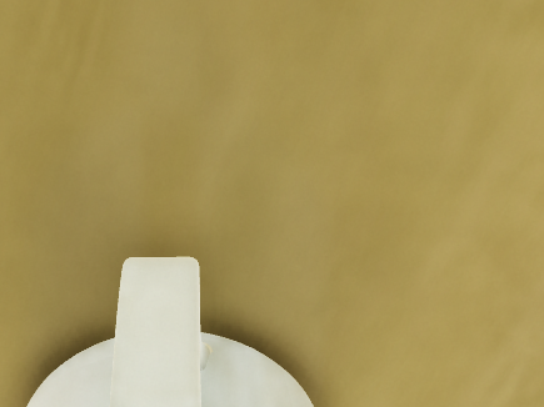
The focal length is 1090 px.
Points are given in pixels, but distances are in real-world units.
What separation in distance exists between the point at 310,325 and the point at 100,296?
1.97 inches

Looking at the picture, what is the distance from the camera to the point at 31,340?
0.849ft

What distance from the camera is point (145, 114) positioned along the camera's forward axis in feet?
0.746

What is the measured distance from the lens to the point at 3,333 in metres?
0.257

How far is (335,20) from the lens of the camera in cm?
21.9

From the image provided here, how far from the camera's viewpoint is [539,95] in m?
0.231

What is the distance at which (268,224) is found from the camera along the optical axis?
0.802 ft

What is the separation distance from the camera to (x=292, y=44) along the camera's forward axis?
0.221m

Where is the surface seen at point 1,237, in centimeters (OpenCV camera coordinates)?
(-6.1, 0.8, 24.2)

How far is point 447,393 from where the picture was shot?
275 millimetres

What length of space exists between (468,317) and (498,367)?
1.8cm

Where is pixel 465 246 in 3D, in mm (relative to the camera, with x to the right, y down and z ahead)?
(44, 10, 251)

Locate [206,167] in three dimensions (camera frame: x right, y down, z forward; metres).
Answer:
(-0.014, -0.008, 0.236)

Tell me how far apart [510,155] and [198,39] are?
0.239 feet

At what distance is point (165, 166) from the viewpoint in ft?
0.770
